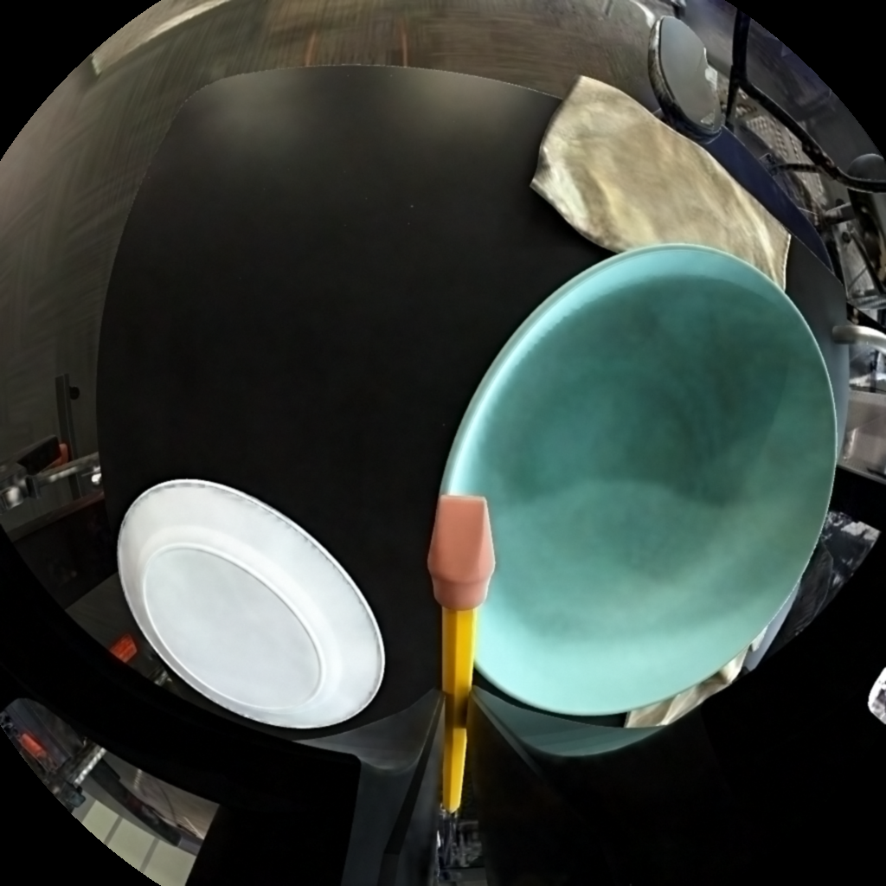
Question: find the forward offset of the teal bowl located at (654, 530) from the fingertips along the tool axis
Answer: About 3.0in, forward only.

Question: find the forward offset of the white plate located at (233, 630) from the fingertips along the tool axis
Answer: About 2.6in, forward only.

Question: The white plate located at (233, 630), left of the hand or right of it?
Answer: Confirmed: left.

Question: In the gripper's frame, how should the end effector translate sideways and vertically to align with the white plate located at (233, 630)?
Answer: Move 4.8in to the left and 1.8in down.

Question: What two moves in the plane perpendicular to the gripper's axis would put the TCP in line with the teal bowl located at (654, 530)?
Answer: Shift 4.2in to the right and 0.5in up.

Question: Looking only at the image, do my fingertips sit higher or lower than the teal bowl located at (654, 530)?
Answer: In the image, the fingertips appear lower than the teal bowl located at (654, 530).

